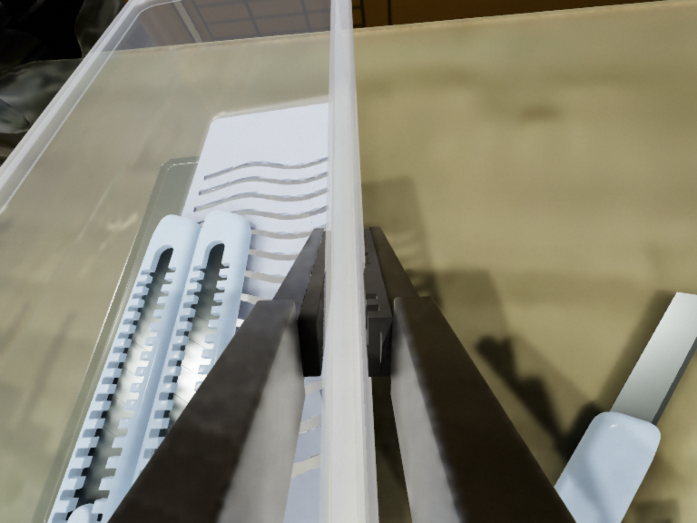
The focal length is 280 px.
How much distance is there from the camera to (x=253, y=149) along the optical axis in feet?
0.558

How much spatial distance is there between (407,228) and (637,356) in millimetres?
149

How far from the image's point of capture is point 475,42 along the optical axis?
0.916 feet

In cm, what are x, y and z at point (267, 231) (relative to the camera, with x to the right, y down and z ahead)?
(-4.0, -1.5, 14.0)

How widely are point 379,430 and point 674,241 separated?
0.214 metres

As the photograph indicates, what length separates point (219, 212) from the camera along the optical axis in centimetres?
13.7

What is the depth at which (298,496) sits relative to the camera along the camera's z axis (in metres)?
0.089

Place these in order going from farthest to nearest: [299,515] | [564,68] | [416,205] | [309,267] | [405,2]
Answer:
[405,2] → [564,68] → [416,205] → [299,515] → [309,267]

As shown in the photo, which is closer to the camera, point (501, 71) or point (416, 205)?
point (416, 205)

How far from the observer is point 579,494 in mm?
129

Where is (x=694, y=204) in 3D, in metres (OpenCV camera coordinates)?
(0.223, -0.036, 0.183)

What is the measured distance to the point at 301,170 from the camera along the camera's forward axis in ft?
0.513

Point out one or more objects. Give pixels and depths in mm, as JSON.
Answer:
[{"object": "white slotted plate", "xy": [224, 152], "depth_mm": 172}, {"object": "utility knife", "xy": [631, 440], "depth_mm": 132}]

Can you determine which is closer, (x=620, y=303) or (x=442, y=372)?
(x=442, y=372)

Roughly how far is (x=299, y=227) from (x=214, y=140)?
0.095m

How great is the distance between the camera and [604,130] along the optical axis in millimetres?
216

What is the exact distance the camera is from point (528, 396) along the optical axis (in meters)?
0.158

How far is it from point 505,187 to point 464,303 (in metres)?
0.096
